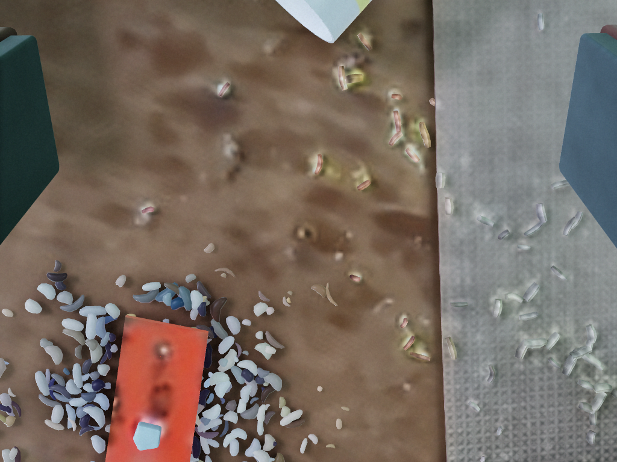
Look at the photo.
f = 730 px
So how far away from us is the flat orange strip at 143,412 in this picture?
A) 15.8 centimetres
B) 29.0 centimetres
B
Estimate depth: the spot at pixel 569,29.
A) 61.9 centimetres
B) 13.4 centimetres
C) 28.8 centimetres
C
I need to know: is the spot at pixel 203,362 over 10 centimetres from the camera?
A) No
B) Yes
B
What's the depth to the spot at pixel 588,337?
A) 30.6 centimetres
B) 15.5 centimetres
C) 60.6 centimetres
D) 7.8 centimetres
A
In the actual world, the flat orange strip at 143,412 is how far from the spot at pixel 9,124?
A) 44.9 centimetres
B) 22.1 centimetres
B
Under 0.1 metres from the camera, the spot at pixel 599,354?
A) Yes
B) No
B
